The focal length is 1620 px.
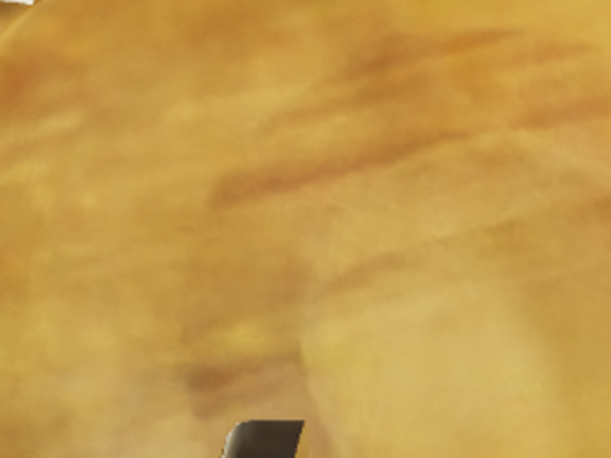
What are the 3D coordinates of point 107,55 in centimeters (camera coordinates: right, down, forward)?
(-4.7, -4.1, 39.8)

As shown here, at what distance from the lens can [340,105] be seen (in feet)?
1.419

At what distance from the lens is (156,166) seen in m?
0.436

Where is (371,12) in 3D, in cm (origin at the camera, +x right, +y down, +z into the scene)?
(1.7, -5.4, 40.8)

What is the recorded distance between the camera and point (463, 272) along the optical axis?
44.7 centimetres

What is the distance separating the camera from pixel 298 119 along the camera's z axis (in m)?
0.435

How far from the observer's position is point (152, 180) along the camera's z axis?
43.8 cm

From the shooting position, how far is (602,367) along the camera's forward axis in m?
0.438

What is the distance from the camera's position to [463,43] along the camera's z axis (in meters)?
0.412

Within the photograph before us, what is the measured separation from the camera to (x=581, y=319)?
43.8cm

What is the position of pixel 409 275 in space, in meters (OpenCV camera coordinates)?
(0.029, 0.013, 0.453)

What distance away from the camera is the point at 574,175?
42.9 centimetres
